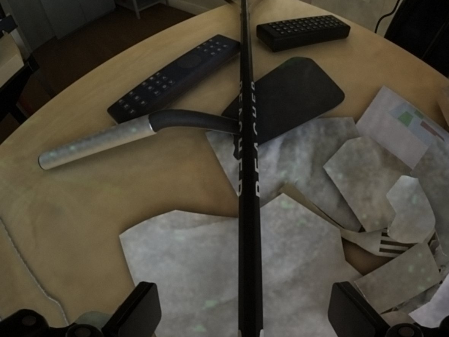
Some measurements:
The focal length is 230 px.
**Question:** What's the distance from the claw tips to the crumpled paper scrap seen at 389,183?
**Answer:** Roughly 144mm.

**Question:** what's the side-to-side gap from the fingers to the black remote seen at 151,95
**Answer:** Left 103mm.

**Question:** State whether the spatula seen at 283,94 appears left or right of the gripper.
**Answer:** Right.

